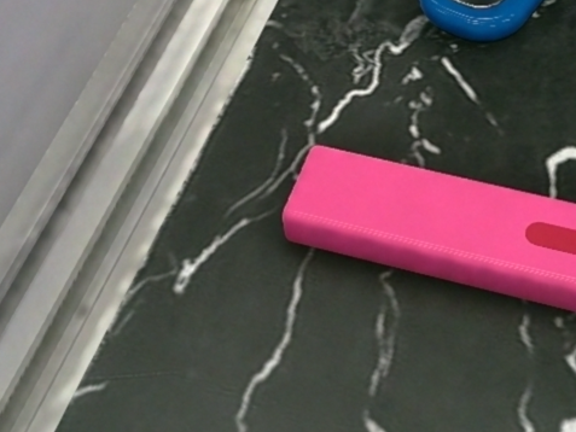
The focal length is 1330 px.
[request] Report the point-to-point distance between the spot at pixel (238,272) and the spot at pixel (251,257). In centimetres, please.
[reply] The distance is about 0.5 centimeters.
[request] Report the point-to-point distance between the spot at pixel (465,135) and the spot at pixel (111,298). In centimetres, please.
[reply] The distance is about 10.3 centimeters.
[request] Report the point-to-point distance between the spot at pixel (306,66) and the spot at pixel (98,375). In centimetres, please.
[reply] The distance is about 11.0 centimeters.
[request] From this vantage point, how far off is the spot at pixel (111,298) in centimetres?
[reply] The depth is 35.0 centimeters.
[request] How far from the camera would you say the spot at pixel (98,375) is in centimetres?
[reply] It's roughly 32.2 centimeters from the lens.
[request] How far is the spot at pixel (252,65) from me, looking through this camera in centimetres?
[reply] Estimated at 37.8 centimeters.
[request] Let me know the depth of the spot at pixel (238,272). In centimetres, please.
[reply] It's roughly 33.7 centimeters from the lens.
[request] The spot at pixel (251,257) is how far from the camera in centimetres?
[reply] Its depth is about 33.9 centimeters.
